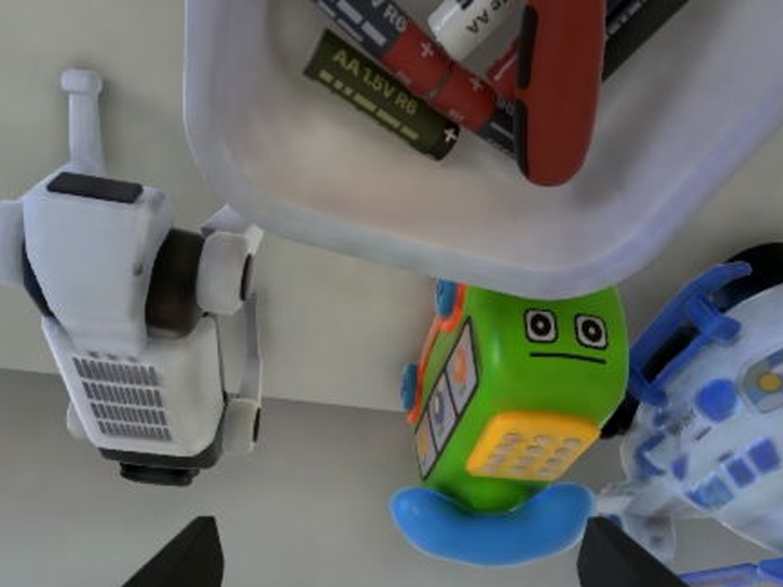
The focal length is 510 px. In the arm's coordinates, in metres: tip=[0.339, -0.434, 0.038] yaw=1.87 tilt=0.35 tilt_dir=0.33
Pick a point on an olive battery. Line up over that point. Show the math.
Olive battery: at (334, 60)
Spot straight below the gripper: (389, 170)
Error right in the picture ≈ -0.016 m
Error up in the picture ≈ 0.044 m
Picture right, in the arm's axes = (cos(yaw), sin(yaw)) = (cos(1.87), sin(1.87)) = (-0.295, 0.956)
Picture up, in the arm's axes = (-sin(yaw), cos(yaw)) = (-0.956, -0.295)
Move = error right × picture right + error up × picture up = -0.016 × (-0.295, 0.956) + 0.044 × (-0.956, -0.295) = (-0.037, -0.028) m
Target = tip + move = (0.339, -0.434) + (-0.037, -0.028) = (0.302, -0.462) m
Length of the move = √((-0.037)² + (-0.028)²) = 0.046 m
Already lined up (within 0.02 m)? 0.046 ≥ 0.02, so no
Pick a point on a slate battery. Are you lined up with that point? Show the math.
Slate battery: at (390, 44)
Spot straight below the gripper: (389, 170)
Error right in the picture ≈ 0.000 m
Error up in the picture ≈ 0.048 m
Picture right, in the arm's axes = (cos(yaw), sin(yaw)) = (cos(1.87), sin(1.87)) = (-0.295, 0.956)
Picture up, in the arm's axes = (-sin(yaw), cos(yaw)) = (-0.956, -0.295)
Move = error right × picture right + error up × picture up = 0.000 × (-0.295, 0.956) + 0.048 × (-0.956, -0.295) = (-0.046, -0.014) m
Target = tip + move = (0.339, -0.434) + (-0.046, -0.014) = (0.293, -0.448) m
Length of the move = √((-0.046)² + (-0.014)²) = 0.048 m
Lined up (within 0.02 m)? 0.048 ≥ 0.02, so no
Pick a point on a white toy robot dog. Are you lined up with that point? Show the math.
White toy robot dog: at (100, 259)
Spot straight below the gripper: (389, 170)
Error right in the picture ≈ -0.068 m
Error up in the picture ≈ 0.021 m, after correcting for the viewing angle (in raw pixels, the point is below the landing spot)
Picture right, in the arm's axes = (cos(yaw), sin(yaw)) = (cos(1.87), sin(1.87)) = (-0.295, 0.956)
Picture up, in the arm's axes = (-sin(yaw), cos(yaw)) = (-0.956, -0.295)
Move = error right × picture right + error up × picture up = -0.068 × (-0.295, 0.956) + 0.021 × (-0.956, -0.295) = (0.000, -0.071) m
Target = tip + move = (0.339, -0.434) + (0.000, -0.071) = (0.339, -0.505) m
Length of the move = √(0.000² + (-0.071)²) = 0.071 m
Lined up (within 0.02 m)? 0.071 ≥ 0.02, so no
